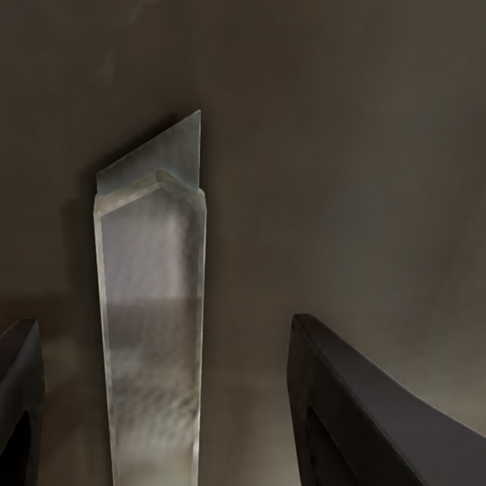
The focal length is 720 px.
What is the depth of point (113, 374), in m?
0.136
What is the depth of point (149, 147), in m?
0.113
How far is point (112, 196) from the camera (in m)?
0.116
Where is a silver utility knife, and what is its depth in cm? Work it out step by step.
Position in the image: (145, 415)
Endpoints: (103, 349), (202, 342)
Size in the image = sqrt((202 - 103)**2 + (349 - 342)**2) = 99 px
Actual size ~ 1.8 cm
Depth = focal length * actual size / size in the image = 720 * 1.8 / 99 = 13.1 cm
